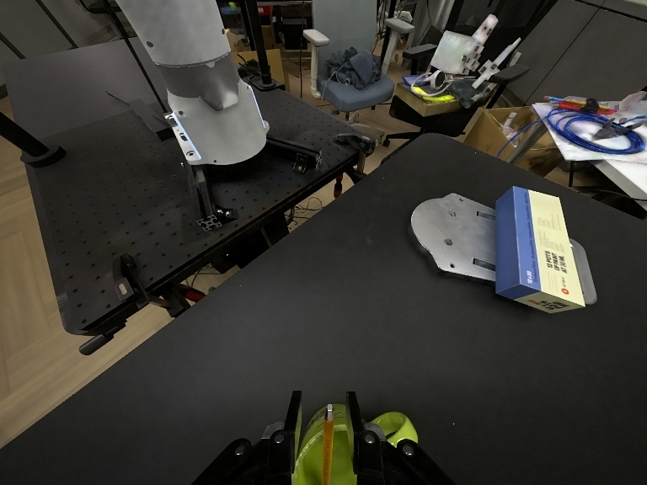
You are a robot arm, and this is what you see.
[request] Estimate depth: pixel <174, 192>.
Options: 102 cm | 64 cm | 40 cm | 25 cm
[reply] 40 cm
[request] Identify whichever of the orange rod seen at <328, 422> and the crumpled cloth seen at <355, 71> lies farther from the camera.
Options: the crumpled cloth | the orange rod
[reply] the crumpled cloth
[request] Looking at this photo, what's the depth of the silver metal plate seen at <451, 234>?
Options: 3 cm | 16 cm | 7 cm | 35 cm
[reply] 35 cm
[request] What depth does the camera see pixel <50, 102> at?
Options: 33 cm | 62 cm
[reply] 62 cm
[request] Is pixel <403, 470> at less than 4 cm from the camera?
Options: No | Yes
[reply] No
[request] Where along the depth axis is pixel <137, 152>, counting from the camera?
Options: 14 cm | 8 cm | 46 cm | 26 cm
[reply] 46 cm
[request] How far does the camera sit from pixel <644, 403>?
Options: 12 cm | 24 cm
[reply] 24 cm
